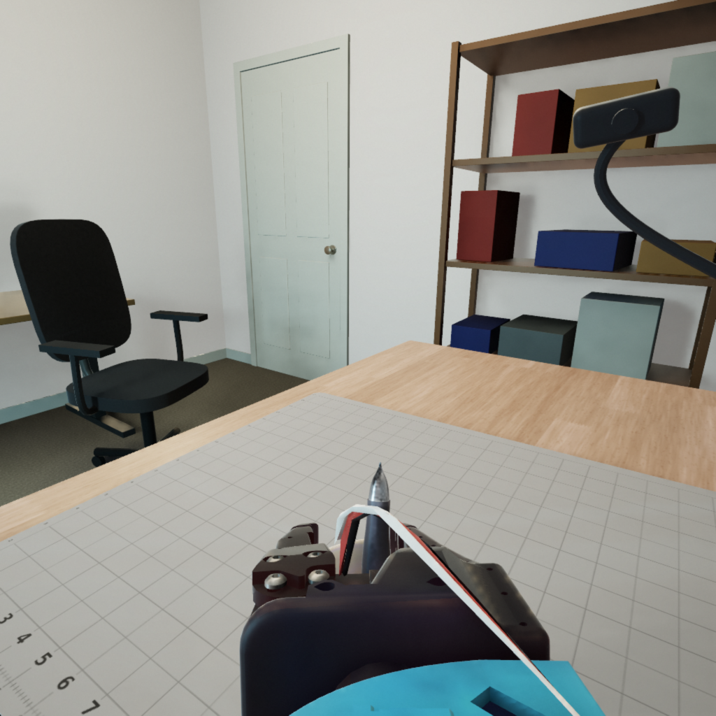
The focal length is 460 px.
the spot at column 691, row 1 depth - 142.0 centimeters
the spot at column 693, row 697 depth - 24.7 centimeters
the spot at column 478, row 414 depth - 61.2 centimeters
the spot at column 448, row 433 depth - 55.1 centimeters
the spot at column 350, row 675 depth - 9.4 centimeters
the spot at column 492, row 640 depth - 9.5 centimeters
